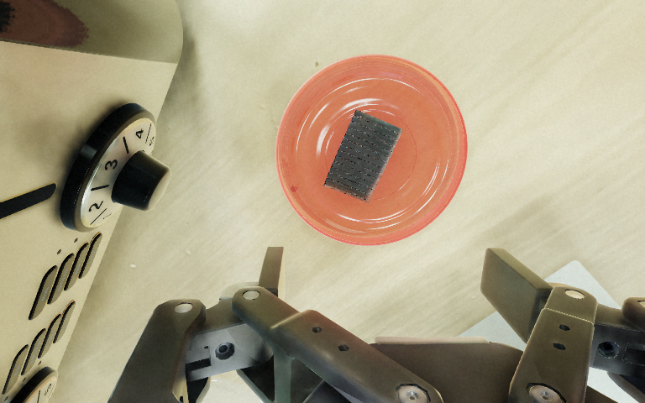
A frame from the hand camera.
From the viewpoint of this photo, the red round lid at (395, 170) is 18.0 cm away.
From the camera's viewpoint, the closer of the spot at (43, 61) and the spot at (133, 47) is the spot at (43, 61).
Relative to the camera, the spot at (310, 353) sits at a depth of 8.2 cm.
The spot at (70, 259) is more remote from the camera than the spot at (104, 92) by 3.3 cm.
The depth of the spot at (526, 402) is 6.9 cm.
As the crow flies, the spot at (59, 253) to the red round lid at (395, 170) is 14.3 cm.
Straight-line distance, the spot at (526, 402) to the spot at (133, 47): 13.9 cm.
